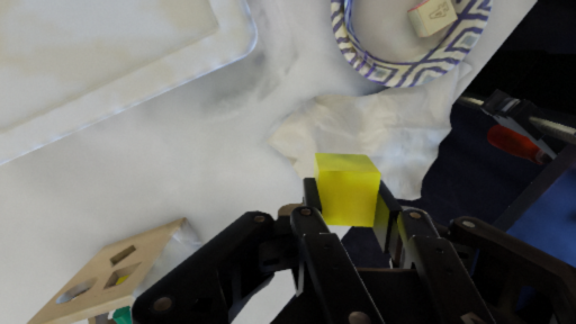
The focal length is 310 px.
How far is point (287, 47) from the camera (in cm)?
34.4
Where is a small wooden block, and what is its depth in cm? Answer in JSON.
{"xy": [429, 24], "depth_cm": 30.0}
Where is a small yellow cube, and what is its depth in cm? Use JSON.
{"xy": [341, 172], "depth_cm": 14.7}
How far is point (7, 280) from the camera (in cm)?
47.7
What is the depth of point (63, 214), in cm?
43.1
